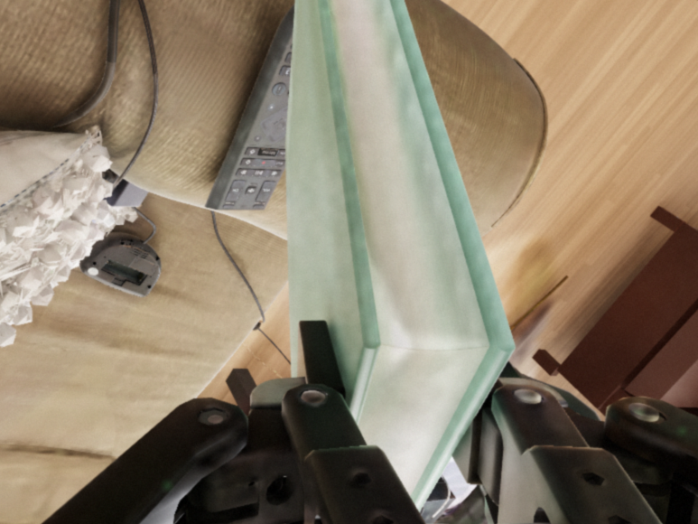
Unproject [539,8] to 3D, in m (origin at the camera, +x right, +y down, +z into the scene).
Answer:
(0.439, -0.595, 1.529)

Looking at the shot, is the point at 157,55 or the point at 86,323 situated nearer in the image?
the point at 157,55

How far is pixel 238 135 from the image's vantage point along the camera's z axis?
0.42 metres

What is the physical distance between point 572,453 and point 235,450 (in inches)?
2.06

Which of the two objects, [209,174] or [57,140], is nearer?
[57,140]

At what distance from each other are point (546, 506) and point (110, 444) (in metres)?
1.00

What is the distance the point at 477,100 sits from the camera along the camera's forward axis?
0.56 meters

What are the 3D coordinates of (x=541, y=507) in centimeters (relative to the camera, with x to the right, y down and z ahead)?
(2.7, 3.5, 10.1)

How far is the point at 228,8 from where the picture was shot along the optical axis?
378 mm

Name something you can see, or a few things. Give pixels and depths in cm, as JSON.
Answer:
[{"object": "teal book", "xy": [359, 126], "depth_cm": 15.8}]

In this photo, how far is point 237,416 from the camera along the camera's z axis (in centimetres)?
11.4

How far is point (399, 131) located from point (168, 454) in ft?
0.31

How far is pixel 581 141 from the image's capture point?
1.94 m

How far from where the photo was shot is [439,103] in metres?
0.53

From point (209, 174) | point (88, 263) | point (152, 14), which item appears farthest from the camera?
point (88, 263)

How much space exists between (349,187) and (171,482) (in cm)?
6.8

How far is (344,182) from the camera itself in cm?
13.7

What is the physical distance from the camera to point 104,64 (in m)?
0.35
